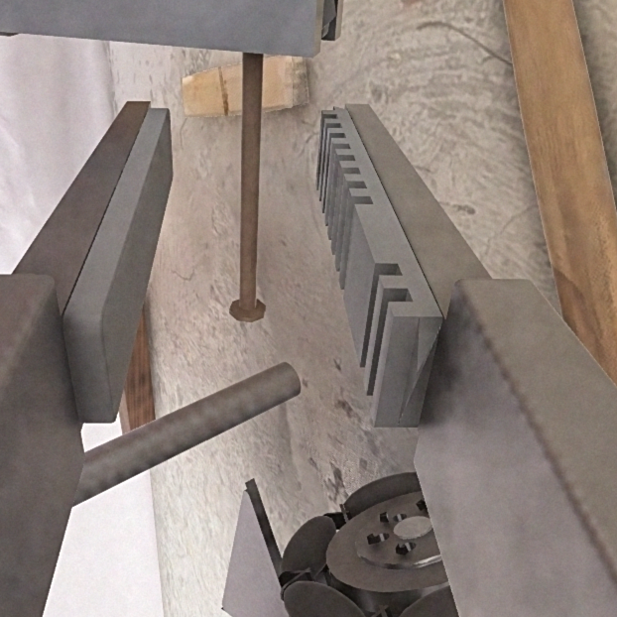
- Quick one: depth of the nail at 249,237 (centimeters)? Digits only.
= 10
- How far back from the lens is the spot at pixel 470,557 (centimeters)? Digits only.
= 4
- Estimate the camera's range to the wooden handled hammer at 562,122. I need it in centimeters. Digits only.
= 31
- Depth to the spot at pixel 3,41, please. I need it in centimeters. Digits only.
= 73
- Along the viewing direction, how far away is the spot at pixel 308,556 (centimeters)? Digits only.
= 39
